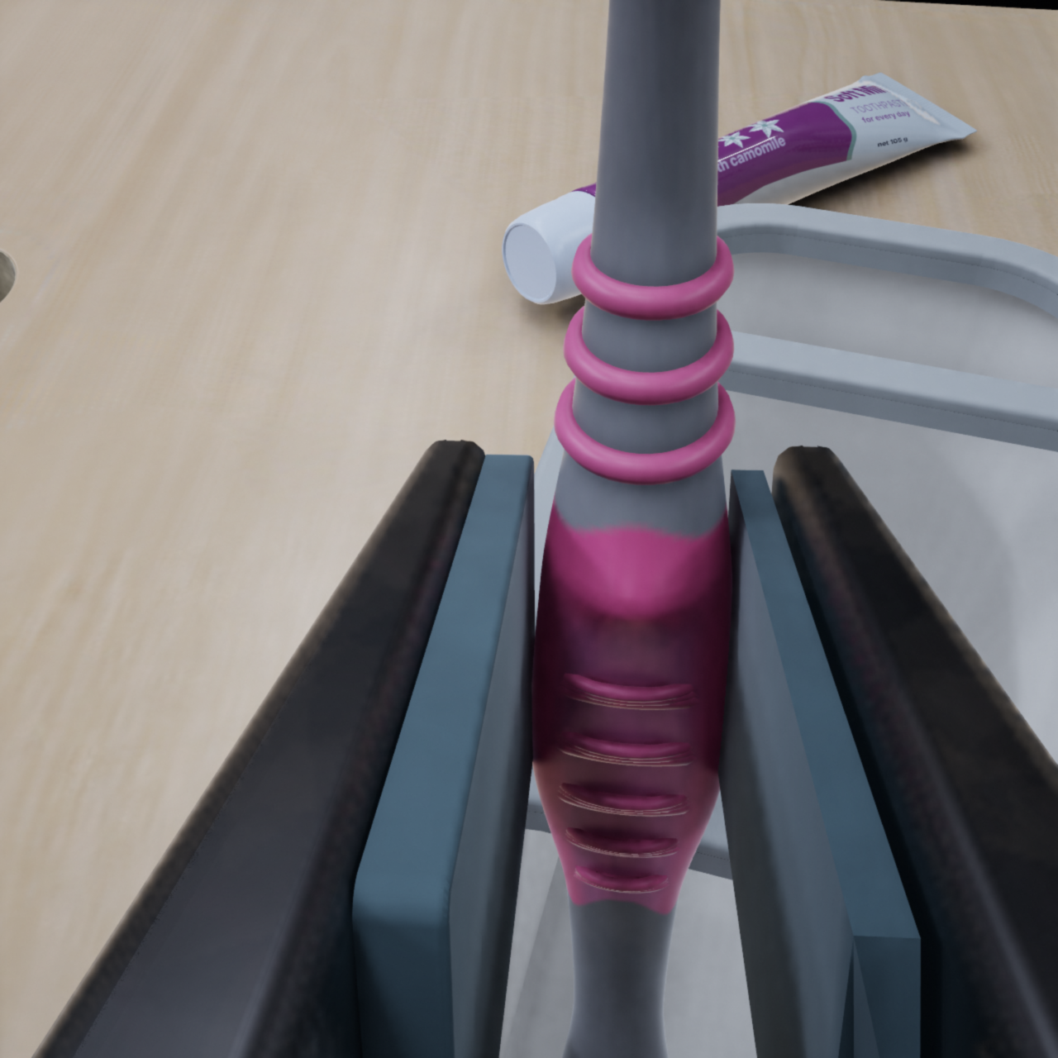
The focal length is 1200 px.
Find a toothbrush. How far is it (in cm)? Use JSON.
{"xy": [626, 455], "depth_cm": 6.5}
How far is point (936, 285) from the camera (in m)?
0.195
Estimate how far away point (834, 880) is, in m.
0.040
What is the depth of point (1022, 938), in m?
0.034
